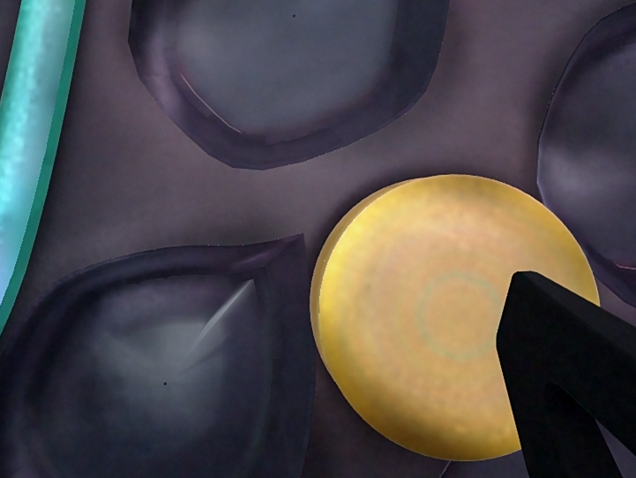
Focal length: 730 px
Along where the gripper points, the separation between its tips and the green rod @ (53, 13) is 69mm.
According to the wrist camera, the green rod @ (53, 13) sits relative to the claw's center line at 19mm up.
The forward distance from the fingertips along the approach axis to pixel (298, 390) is 37mm.
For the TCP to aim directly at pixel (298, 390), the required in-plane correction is 17mm right and 59mm down.
